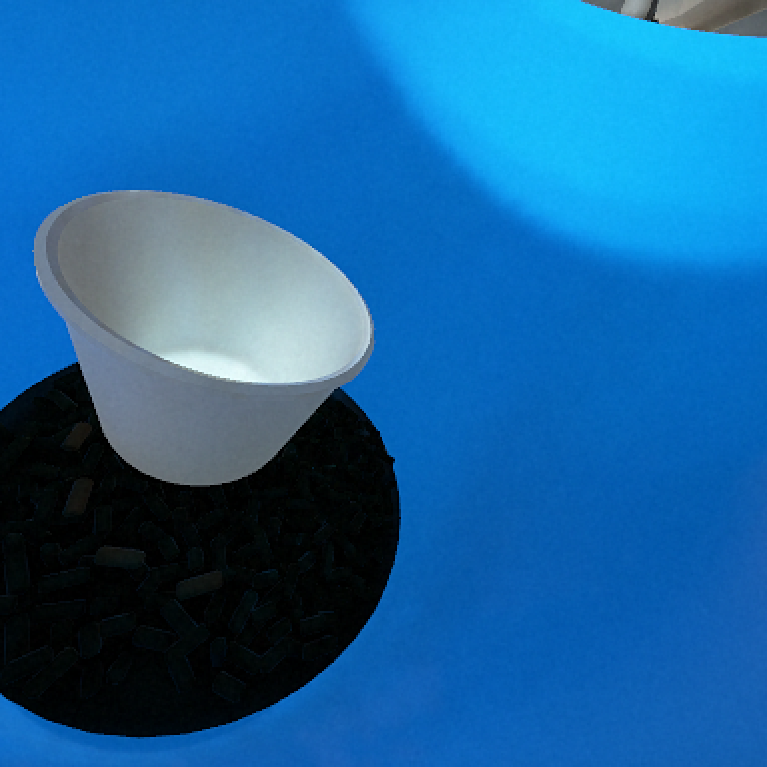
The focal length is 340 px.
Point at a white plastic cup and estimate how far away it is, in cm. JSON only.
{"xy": [202, 402], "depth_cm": 7.3}
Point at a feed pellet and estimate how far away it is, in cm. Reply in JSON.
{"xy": [122, 556], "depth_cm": 9.1}
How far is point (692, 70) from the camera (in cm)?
8.3
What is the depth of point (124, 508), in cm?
10.5
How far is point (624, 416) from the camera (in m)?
0.072
